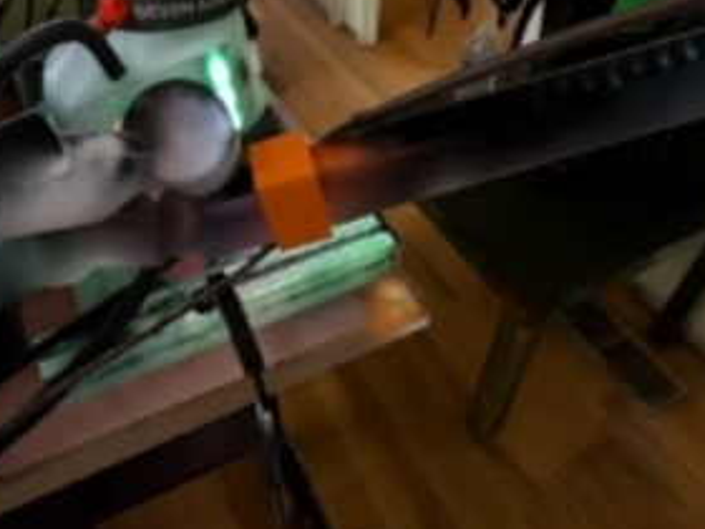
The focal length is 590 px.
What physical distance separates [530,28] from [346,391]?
96.9 cm

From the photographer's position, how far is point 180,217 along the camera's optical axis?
6.94 inches

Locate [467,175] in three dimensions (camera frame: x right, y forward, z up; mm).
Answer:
(37, 200, 30)

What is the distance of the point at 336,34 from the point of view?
2.35 metres

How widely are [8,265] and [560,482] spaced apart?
116.7cm

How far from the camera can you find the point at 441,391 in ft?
4.18

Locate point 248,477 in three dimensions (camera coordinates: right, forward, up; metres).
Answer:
(-0.207, 1.138, -0.412)

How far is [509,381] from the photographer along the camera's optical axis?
3.382ft

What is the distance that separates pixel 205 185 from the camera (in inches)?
7.09

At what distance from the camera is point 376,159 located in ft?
0.61

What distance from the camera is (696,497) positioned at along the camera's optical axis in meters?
1.14

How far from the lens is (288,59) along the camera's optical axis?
7.258ft

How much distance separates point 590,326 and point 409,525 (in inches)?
24.88

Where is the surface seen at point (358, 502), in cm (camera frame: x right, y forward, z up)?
(0.6, 111.1, -44.6)

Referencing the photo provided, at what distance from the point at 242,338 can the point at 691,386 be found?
121.3 centimetres

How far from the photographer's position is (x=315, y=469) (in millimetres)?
1151

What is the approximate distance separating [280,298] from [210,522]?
0.80m
